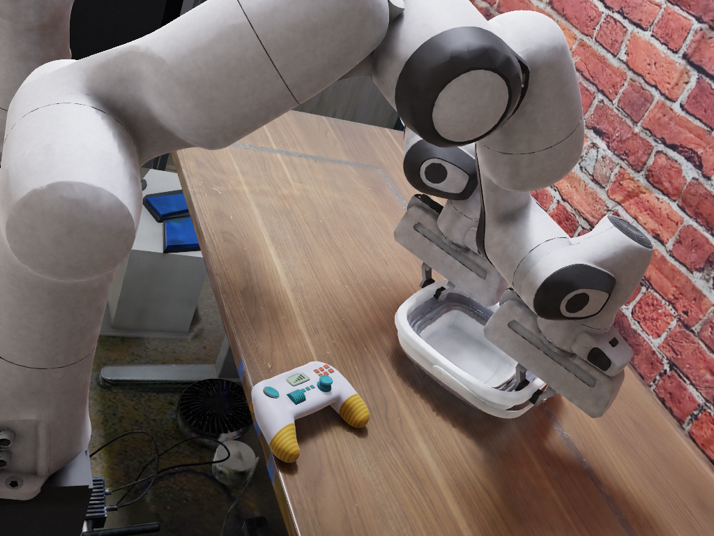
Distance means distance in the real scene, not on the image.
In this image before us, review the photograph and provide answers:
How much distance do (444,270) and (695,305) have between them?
17.85 inches

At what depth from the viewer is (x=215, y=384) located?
2183 mm

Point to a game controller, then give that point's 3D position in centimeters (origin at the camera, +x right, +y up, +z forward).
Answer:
(284, 407), at (-8.9, -17.0, 98.6)

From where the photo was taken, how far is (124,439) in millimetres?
2036

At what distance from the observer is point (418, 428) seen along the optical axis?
1115mm

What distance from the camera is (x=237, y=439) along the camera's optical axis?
6.919 ft

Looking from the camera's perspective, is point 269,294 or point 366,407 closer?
point 366,407

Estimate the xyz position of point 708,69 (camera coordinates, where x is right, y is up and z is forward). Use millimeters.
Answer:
(596, 336, 1365)

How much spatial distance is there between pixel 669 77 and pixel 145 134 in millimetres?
1057

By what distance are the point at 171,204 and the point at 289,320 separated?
1.303m

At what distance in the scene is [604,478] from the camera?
46.06 inches

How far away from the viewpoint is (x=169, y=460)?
2.031m

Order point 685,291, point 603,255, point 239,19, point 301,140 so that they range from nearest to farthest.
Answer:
point 239,19 < point 603,255 < point 685,291 < point 301,140

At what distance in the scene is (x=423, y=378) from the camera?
3.971 ft

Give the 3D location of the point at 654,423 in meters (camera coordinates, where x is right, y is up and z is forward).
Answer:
(0.492, -0.257, 1.333)

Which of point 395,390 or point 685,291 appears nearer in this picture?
point 395,390

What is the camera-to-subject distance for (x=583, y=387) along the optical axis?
42.76 inches

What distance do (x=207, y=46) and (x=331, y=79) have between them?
0.346 feet
